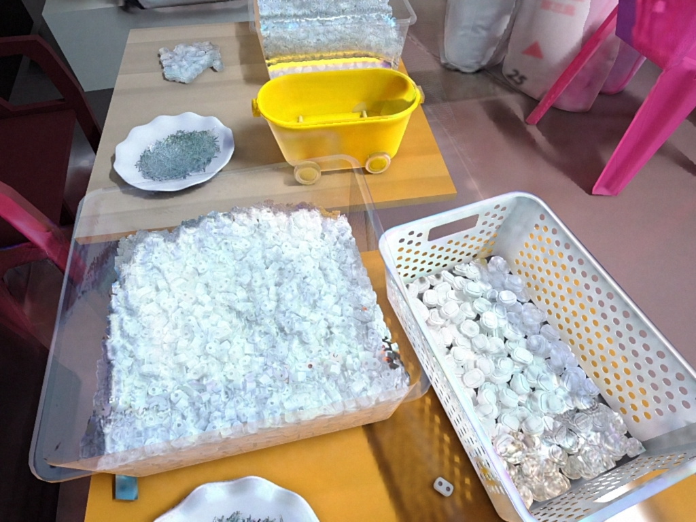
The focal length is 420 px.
Relative to the camera, the surface at (x=446, y=160) sits at a depth of 143.6 cm.
In terms of distance to the camera, between the yellow plastic tub at (x=310, y=100) and the clear plastic box at (x=331, y=191) the larger belongs to the yellow plastic tub.
Of the two, the surface at (x=198, y=88) and the surface at (x=616, y=238), the farther is the surface at (x=616, y=238).
As the crow flies, the yellow plastic tub at (x=310, y=100) to the clear plastic box at (x=331, y=191) is 25.3 cm.
Between the surface at (x=279, y=486) and the surface at (x=527, y=189), the one lying at greater depth is the surface at (x=527, y=189).
The picture puts the surface at (x=351, y=11) at a depth of 83.6 cm.
